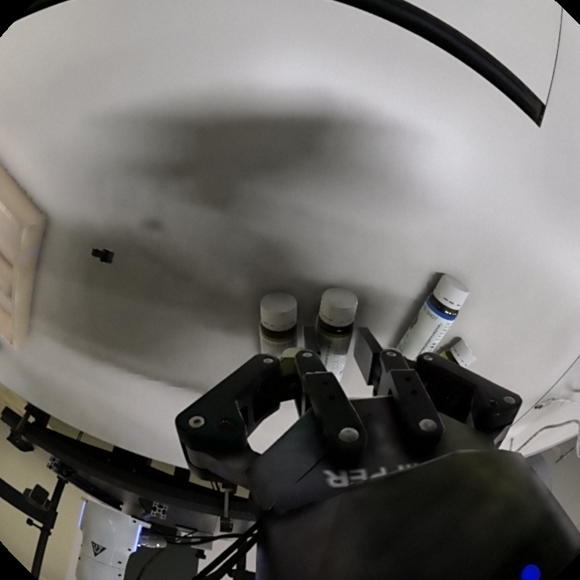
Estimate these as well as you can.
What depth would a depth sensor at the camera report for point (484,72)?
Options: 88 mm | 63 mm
88 mm
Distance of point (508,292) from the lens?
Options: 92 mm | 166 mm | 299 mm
166 mm
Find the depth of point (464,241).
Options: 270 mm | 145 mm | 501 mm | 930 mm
145 mm
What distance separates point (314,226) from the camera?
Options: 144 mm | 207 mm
144 mm
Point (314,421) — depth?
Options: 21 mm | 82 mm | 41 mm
82 mm
